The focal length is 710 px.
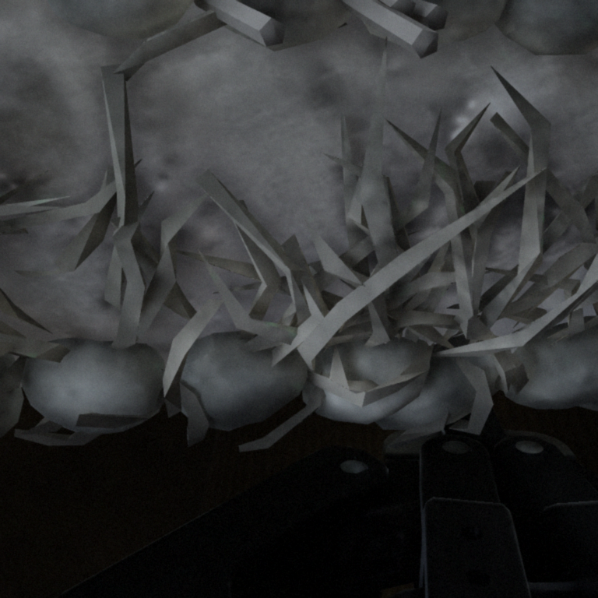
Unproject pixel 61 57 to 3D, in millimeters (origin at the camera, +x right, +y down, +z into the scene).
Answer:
(-24, -24, 71)

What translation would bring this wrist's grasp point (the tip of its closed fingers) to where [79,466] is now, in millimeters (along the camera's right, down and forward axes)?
(-96, 22, 31)

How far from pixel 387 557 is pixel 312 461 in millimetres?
20

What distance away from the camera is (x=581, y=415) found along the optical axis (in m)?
0.199

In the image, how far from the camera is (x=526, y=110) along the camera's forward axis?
0.075m

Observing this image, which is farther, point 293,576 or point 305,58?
point 293,576

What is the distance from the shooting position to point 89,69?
0.236 feet

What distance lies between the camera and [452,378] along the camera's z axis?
0.095m

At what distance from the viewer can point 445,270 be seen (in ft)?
0.277

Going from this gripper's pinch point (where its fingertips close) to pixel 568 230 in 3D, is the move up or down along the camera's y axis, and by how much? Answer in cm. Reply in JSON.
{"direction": "up", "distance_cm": 3.4}

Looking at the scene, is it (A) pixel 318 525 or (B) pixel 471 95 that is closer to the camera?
(B) pixel 471 95

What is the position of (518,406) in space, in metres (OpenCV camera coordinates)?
(0.065, 0.032, 0.212)

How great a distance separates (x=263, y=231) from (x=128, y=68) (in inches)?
0.79

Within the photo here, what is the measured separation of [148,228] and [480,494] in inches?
2.59

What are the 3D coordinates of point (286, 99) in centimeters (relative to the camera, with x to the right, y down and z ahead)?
(-0.1, -2.2, 7.8)

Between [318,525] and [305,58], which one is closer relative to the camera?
[305,58]

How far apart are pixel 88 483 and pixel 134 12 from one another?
162 millimetres

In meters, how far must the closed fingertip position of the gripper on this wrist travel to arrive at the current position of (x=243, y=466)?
0.103

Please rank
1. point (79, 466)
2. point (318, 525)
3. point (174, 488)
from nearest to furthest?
point (318, 525)
point (79, 466)
point (174, 488)

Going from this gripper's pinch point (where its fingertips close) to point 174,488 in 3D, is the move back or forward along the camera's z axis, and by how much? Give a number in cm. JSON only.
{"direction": "forward", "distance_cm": 7.2}

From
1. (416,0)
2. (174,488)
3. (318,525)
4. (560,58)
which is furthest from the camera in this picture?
(174,488)

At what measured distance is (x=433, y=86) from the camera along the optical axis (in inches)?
3.22

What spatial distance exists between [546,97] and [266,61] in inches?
1.35

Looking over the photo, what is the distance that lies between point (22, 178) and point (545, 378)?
73 mm

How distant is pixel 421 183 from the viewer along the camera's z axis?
3.00 inches

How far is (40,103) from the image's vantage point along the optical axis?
0.072 metres

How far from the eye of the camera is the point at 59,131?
0.073 meters
